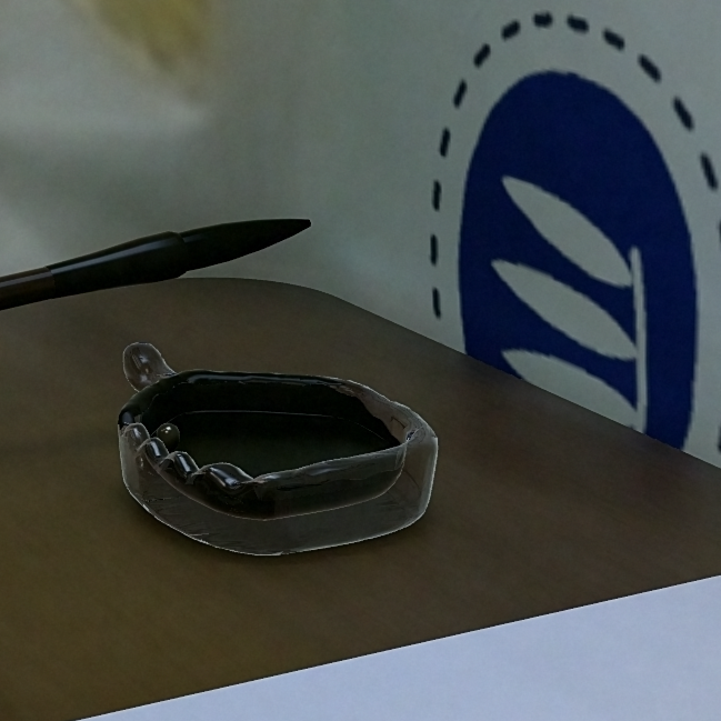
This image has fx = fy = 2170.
### Would you say the point at <679, 561> is behind the point at <294, 371>, depth-wise, from the camera's view?
Nope

### depth of the point at <46, 443>
Write numbers in words.
Five hundred thirty-two millimetres

### I wonder if the point at <243, 624> is further away from the camera than the brush at <87, 272>.
Nope

### Less than 760 millimetres between the lens and the dish at <262, 466>?
Yep

### Based on this photo, what's the distance between the dish at <262, 466> and the point at <537, 400>? Write numbers in words.
One hundred seventeen millimetres

### how far is it the brush at <87, 272> to the point at <36, 543>
Write numbers in words.
Seventy-five millimetres

### The point at <243, 624> from the point at <679, 561>, distance? Write numbers in words.
One hundred two millimetres

### What distance is the point at <354, 666> from the camera at? Write numbers in words.
Four hundred nine millimetres

